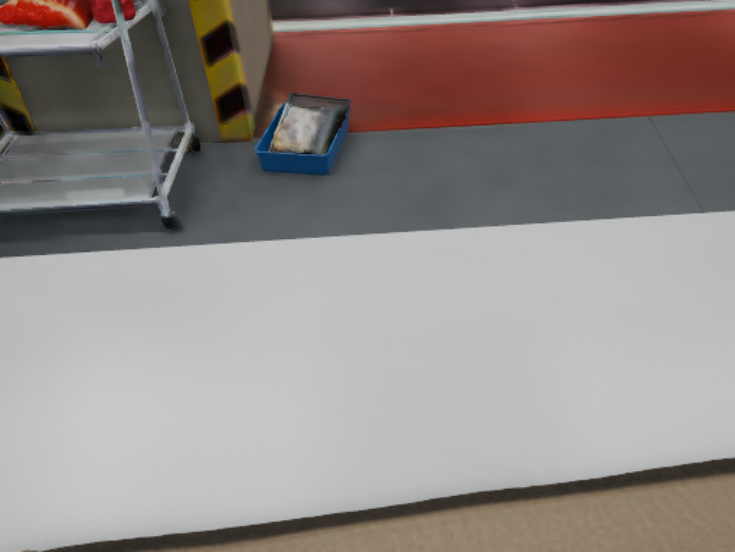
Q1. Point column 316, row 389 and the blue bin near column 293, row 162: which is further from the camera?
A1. The blue bin near column 293, row 162

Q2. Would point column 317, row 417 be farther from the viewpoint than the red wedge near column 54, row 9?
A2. No

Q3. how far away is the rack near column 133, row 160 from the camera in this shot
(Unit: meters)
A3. ~1.964 meters

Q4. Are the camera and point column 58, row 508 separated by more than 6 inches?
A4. Yes

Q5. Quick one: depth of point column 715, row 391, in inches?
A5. ~14.2 inches

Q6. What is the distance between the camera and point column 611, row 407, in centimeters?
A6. ~35.7 centimeters

